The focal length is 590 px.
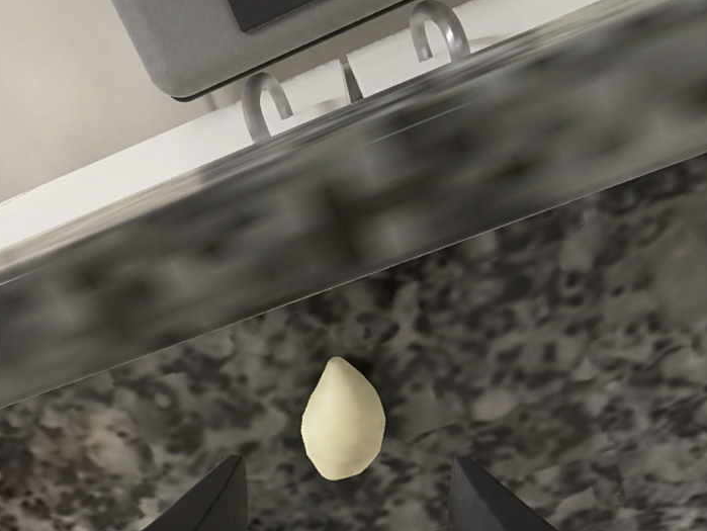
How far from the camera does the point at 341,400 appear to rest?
4.96 inches

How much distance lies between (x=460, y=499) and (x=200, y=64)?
0.73 metres

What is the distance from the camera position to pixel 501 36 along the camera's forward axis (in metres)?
0.30

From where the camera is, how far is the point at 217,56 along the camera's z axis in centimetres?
73.9

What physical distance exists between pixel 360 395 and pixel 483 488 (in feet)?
0.13

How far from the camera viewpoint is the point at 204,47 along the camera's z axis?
0.73m

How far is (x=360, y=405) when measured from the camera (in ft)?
0.42

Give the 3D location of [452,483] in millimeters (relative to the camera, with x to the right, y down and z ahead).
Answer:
(19, 41, 110)

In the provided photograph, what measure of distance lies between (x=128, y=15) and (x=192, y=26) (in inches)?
3.02

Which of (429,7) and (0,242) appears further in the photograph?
(0,242)

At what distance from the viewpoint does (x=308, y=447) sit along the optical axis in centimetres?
13.1

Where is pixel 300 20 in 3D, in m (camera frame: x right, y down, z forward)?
(-0.064, -0.289, 0.729)

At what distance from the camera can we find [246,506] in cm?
11.0

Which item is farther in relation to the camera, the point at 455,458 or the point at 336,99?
the point at 336,99

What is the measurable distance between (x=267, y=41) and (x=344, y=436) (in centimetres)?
69.2

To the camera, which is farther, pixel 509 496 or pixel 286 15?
pixel 286 15

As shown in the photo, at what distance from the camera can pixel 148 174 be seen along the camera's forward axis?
37.4cm

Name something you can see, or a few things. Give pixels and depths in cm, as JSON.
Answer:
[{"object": "garlic clove", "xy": [335, 448], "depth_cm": 12.6}]
